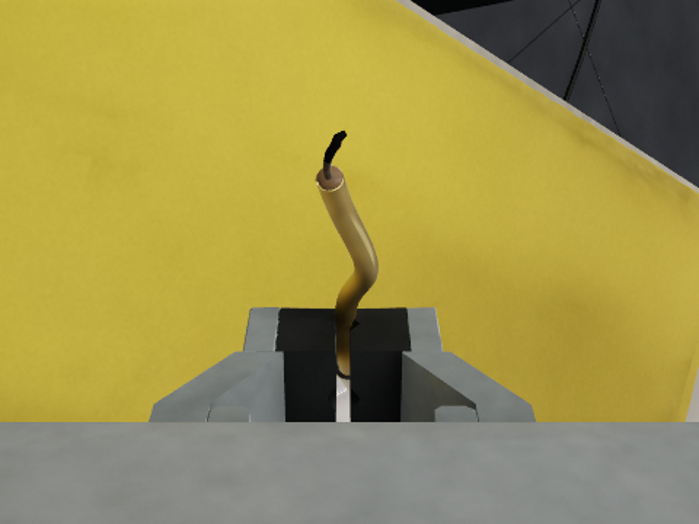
Given pixel (x=594, y=21) and pixel (x=118, y=322), return the one farther from the camera.
pixel (x=594, y=21)
Report the depth value at pixel (x=503, y=13). Use centimeters.
157.6
closest to cam between pixel (x=242, y=316) and pixel (x=117, y=467)?
pixel (x=117, y=467)
Kindly provide the distance between pixel (x=118, y=322) and pixel (x=594, y=21). Use centimeters.
152.8
Judging from the image, how far is pixel (x=117, y=467) from pixel (x=242, y=316), in centimeters?
21.4
From where the camera stands, is pixel (x=468, y=430) or pixel (x=262, y=373) closer?
pixel (x=468, y=430)
